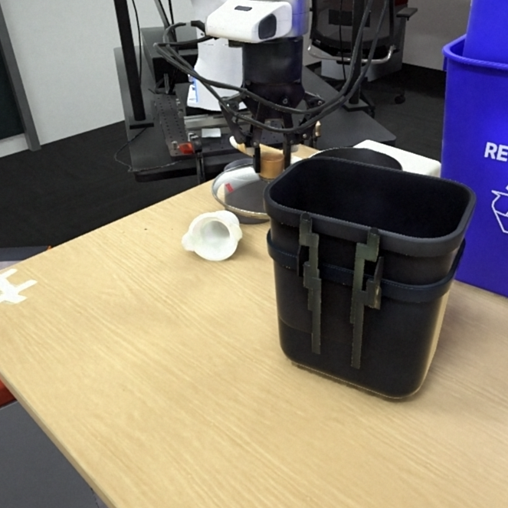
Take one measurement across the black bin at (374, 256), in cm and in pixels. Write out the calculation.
Real size ~ 16.9 cm
Opposite edges: (271, 237), (448, 271)
Size in the image = sqrt((448 - 271)**2 + (271 - 237)**2) = 180 px
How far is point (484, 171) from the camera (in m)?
0.64
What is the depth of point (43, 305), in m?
0.72
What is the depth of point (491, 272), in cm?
70.8
